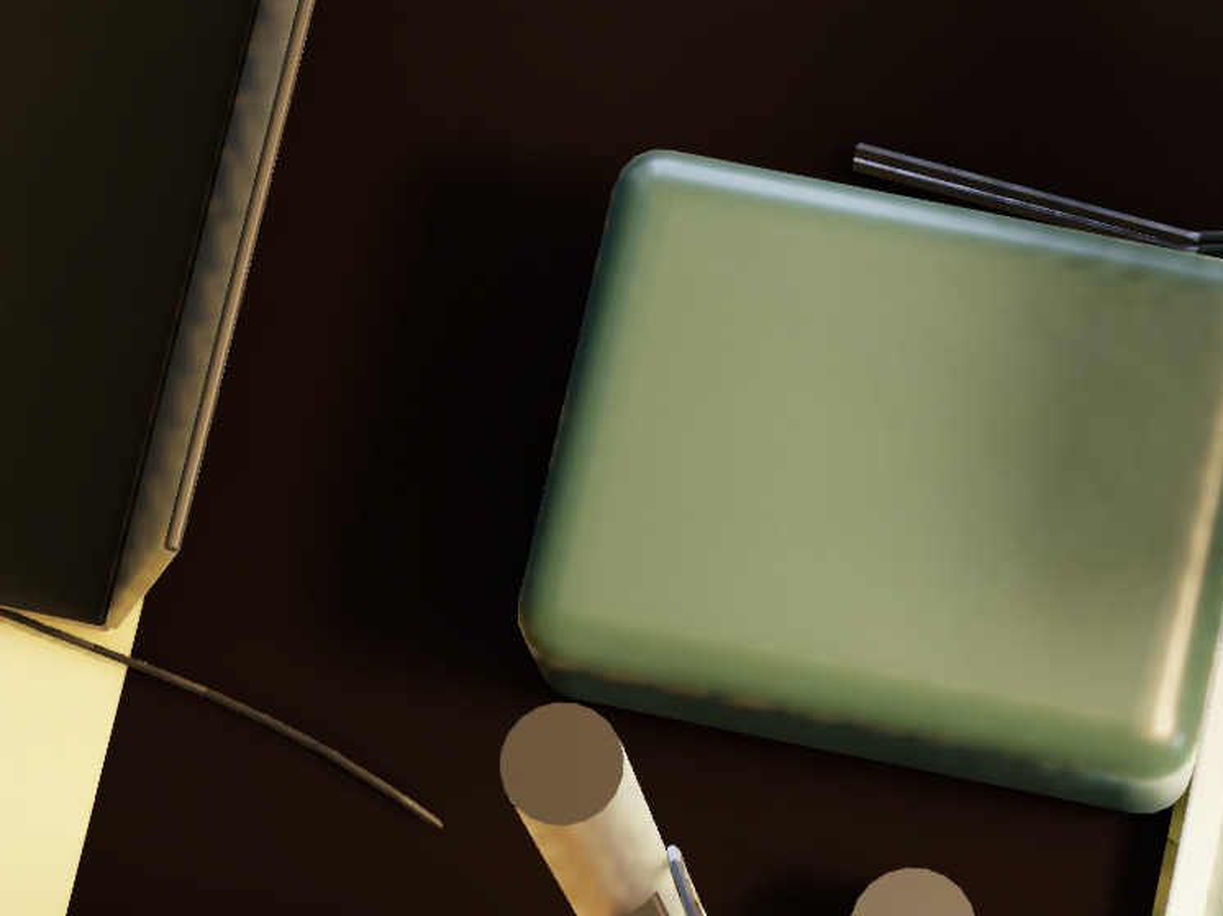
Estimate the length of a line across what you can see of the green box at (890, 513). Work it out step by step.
True size ≈ 22.1 cm
Opposite edges: (842, 753), (952, 205)
Apparent size = √((952 - 842)² + (753 - 205)²) = 559 px
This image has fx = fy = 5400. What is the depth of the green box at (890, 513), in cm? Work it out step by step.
Depth = focal length × true size / apparent size = 5400 × 22.1 / 559 = 213.5 cm
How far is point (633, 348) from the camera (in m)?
2.10
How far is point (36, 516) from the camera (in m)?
2.21
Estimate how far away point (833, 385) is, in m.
2.10
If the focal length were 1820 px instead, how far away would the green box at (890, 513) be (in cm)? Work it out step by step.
Depth = focal length × true size / apparent size = 1820 × 22.1 / 559 = 72.0 cm
